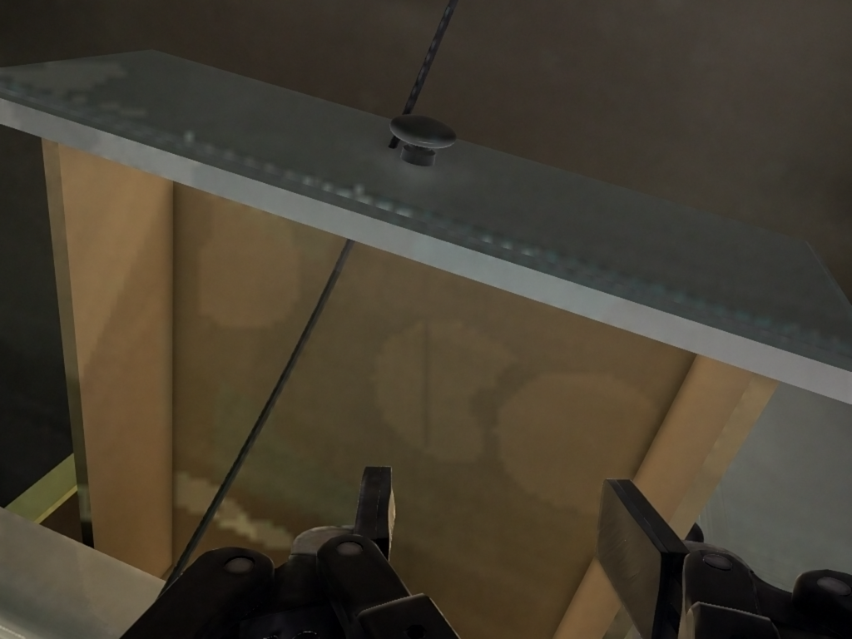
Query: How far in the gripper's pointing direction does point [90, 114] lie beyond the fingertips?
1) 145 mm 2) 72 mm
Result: 1
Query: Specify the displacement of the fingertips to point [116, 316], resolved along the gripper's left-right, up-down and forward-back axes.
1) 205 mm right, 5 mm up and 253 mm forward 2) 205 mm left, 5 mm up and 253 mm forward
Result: 2
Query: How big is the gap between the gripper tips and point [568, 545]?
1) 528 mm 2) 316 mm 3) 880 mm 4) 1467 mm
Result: 2
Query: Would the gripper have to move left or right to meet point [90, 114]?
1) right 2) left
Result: 2
